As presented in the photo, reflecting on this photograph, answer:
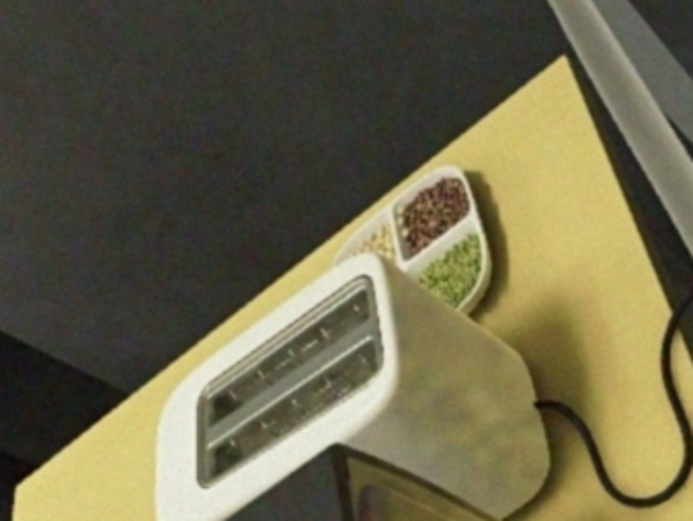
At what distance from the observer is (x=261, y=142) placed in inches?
47.00

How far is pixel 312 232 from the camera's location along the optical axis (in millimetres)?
1296

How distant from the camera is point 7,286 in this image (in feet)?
4.277

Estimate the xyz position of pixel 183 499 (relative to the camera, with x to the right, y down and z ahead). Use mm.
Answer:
(-106, 155, 656)

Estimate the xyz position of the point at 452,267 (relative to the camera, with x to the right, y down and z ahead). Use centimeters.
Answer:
(8.3, 0.7, 82.4)

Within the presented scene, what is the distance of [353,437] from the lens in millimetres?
583

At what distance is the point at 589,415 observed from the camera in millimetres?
674

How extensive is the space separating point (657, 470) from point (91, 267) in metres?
0.853

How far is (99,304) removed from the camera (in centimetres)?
134.2

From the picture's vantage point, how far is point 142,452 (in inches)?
41.06

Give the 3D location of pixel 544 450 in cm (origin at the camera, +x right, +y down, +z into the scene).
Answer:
(12.8, 12.3, 66.0)

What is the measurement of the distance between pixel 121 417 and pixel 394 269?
1.861 ft

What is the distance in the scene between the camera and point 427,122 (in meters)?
1.187

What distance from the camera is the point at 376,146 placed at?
1.207m
